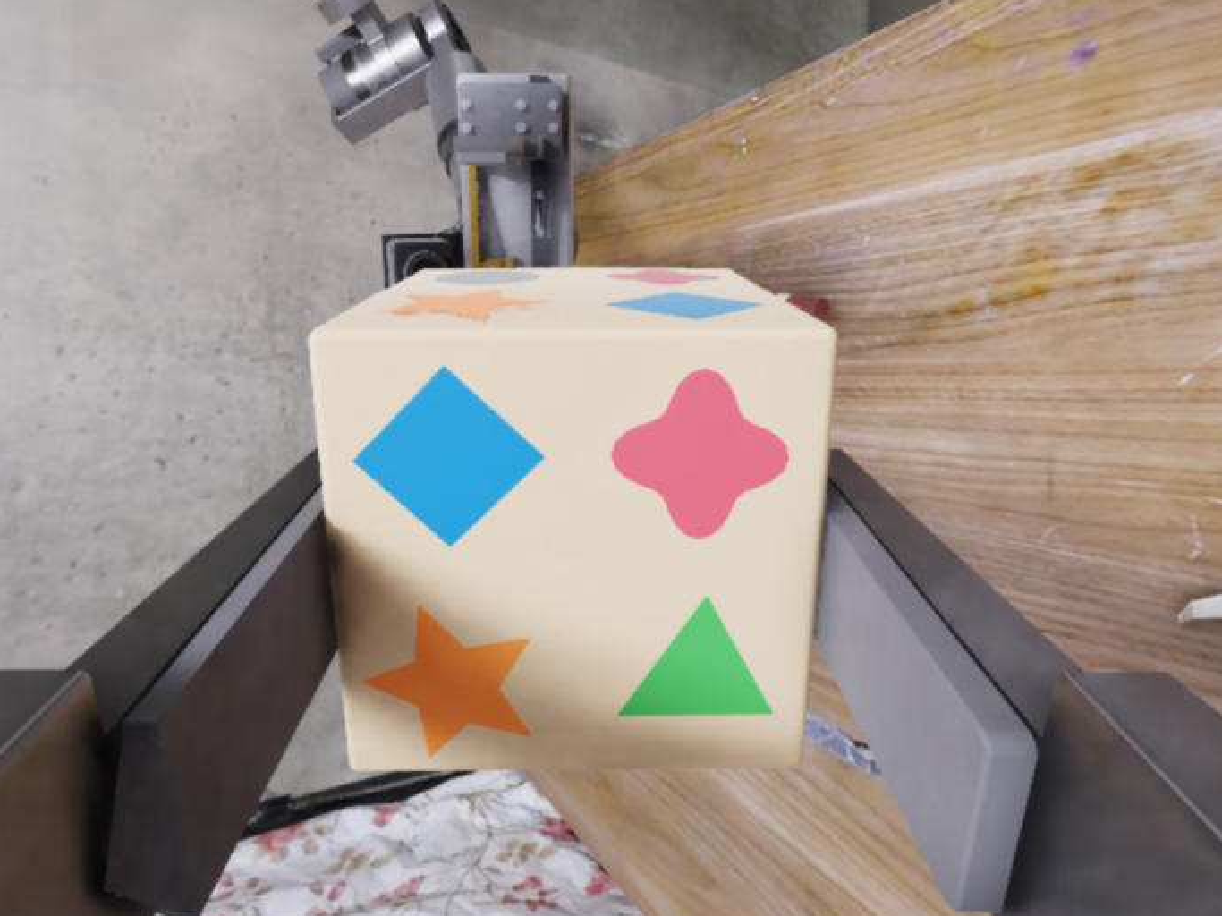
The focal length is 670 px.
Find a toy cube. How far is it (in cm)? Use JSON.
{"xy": [605, 578], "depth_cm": 6.6}
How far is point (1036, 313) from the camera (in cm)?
35.1
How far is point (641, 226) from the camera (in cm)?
66.1
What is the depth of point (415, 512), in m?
0.064
